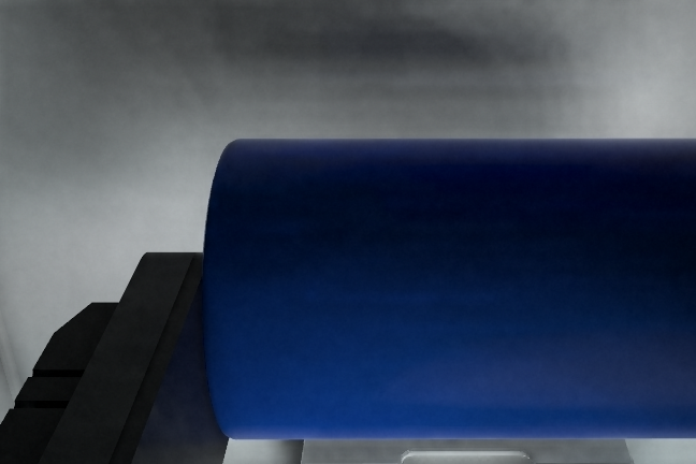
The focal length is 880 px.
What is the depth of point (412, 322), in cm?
8.3
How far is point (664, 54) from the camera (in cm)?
12.1
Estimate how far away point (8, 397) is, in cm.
14.7
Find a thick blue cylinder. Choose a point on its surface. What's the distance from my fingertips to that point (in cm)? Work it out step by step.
Where the fingertips would meet: at (495, 337), depth ≈ 9.3 cm
Thick blue cylinder: at (618, 246), depth ≈ 8.4 cm
Ahead = object depth - fingertip depth = 8.4 - 9.3 = -0.9 cm
Right of the fingertips ≈ 1.1 cm
Down from the fingertips ≈ -1.0 cm
Total distance = sqrt(ahead^2 + right^2 + down^2) = sqrt((-0.9)^2 + 1.1^2 + (-1.0)^2) = 1.7 cm
